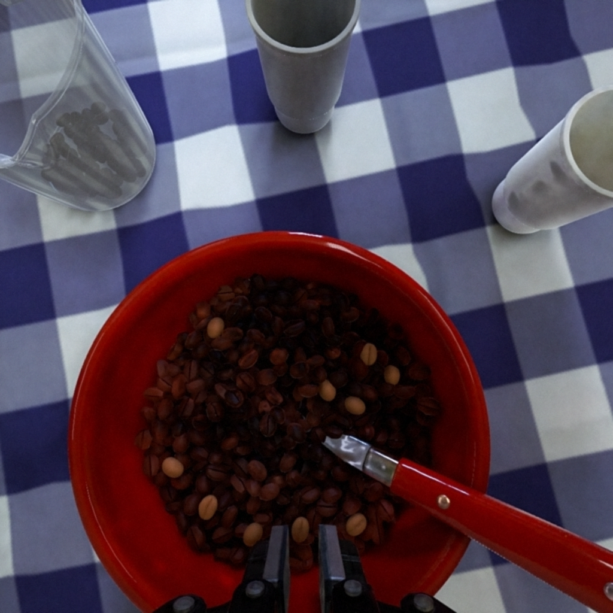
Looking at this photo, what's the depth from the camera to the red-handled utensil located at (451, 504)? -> roughly 135 millimeters
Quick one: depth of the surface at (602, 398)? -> roughly 197 millimeters
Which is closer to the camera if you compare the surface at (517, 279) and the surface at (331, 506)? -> the surface at (331, 506)
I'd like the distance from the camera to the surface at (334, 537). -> roughly 134 millimeters
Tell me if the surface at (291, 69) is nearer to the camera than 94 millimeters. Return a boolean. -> false
